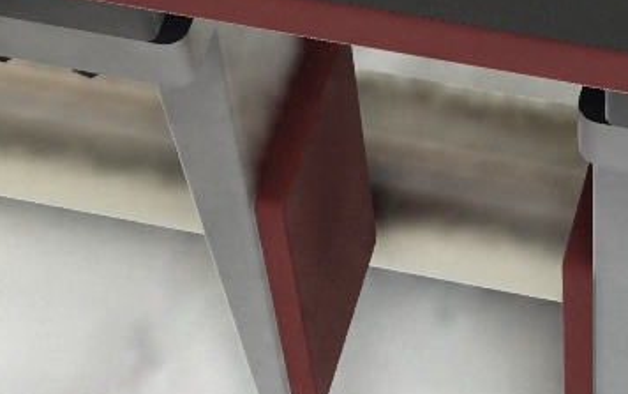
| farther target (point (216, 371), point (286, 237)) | point (216, 371) |
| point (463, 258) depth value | 29 cm |
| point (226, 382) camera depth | 30 cm |
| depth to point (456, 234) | 29 cm |
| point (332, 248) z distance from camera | 27 cm |
